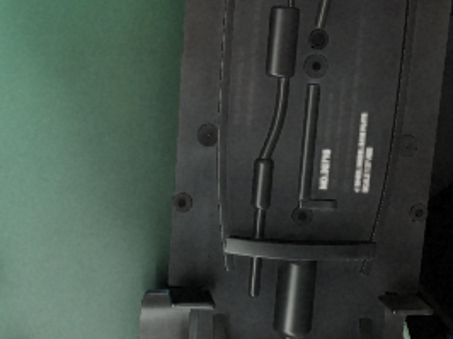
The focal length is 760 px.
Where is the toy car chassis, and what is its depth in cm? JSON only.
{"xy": [319, 222], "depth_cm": 19.9}
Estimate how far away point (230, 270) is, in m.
0.20
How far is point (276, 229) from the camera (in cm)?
19.8
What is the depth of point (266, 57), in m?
0.19
